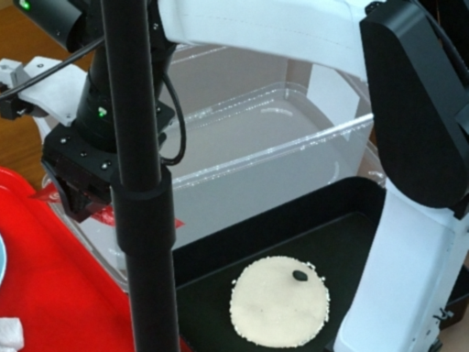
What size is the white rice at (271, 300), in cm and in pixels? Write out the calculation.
Physical size ≈ 8.8 cm
Endpoints: (231, 297), (328, 306)
Size in the image = √((328 − 231)² + (306 − 297)²) = 97 px
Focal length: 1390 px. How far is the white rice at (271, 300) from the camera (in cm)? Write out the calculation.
Depth = focal length × physical size / size in the image = 1390 × 8.8 / 97 = 126.1 cm
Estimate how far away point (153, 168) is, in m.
0.670
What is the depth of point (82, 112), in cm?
106.6
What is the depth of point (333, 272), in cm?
131.4
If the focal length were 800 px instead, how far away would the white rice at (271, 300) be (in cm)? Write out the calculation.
Depth = focal length × physical size / size in the image = 800 × 8.8 / 97 = 72.6 cm
